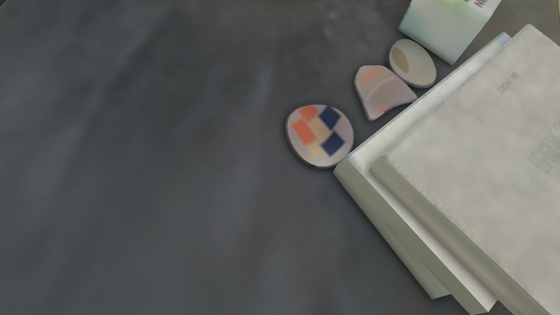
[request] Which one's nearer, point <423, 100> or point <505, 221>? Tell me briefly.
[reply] Measured from the camera, the closer of point <423, 100> and point <505, 221> is point <505, 221>.
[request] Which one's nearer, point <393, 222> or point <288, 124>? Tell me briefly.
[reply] Measured from the camera, the closer of point <393, 222> and point <288, 124> is point <393, 222>.
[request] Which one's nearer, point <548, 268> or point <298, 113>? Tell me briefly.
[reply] Measured from the camera, the closer of point <548, 268> and point <298, 113> is point <548, 268>.
